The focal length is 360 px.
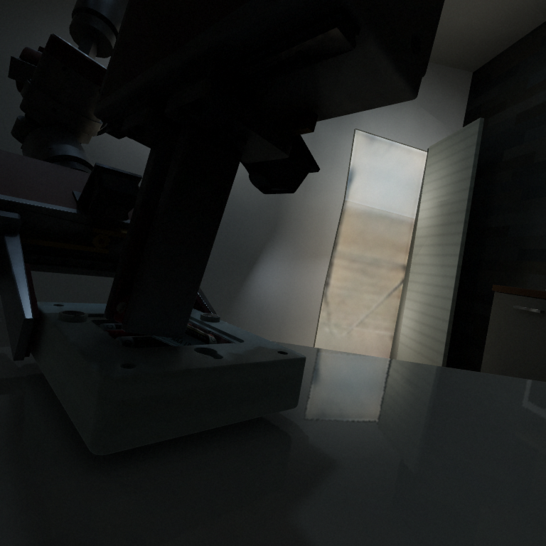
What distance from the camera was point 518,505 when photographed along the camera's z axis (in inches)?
4.56

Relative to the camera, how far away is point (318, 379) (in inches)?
8.25

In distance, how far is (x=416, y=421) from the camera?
171 mm

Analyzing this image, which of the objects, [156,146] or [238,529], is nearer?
[238,529]

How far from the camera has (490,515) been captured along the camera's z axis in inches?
4.27

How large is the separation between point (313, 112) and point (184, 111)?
42 mm

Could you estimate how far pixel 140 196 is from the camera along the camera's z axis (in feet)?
0.45

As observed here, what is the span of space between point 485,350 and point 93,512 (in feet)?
6.58

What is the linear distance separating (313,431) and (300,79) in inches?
4.98

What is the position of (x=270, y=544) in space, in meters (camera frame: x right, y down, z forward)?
(-0.001, 0.063, 0.083)

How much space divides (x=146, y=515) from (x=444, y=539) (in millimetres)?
77

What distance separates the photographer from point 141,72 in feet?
0.45

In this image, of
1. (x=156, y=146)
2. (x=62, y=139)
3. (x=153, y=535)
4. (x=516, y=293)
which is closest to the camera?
(x=153, y=535)

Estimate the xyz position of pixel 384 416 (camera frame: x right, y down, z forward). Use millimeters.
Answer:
(53, 69, 171)

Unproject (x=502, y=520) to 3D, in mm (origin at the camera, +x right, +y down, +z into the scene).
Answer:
(68, 74, 107)

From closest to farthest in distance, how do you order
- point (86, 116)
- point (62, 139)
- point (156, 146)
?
point (156, 146)
point (62, 139)
point (86, 116)

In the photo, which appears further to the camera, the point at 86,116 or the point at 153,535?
the point at 86,116

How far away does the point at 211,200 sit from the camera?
130 millimetres

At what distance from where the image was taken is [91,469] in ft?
0.32

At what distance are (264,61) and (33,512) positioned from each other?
0.12m

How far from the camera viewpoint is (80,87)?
0.34 m

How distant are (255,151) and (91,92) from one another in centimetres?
30.2

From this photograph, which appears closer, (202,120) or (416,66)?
(416,66)
